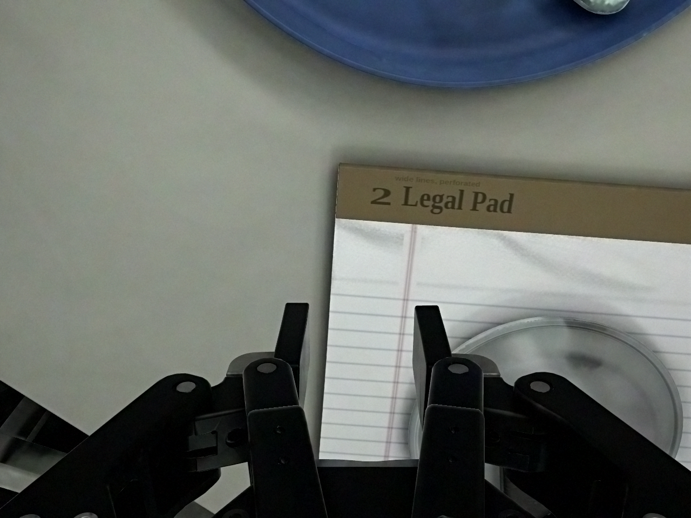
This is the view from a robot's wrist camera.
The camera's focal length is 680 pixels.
Which has the larger depth value, point (x=230, y=165) or point (x=273, y=443)?
point (x=230, y=165)
Which has the larger depth value, point (x=314, y=49) or point (x=67, y=315)?
point (x=67, y=315)
depth from camera for point (x=17, y=186)
Give it in inches. Leave out the unit.
11.6
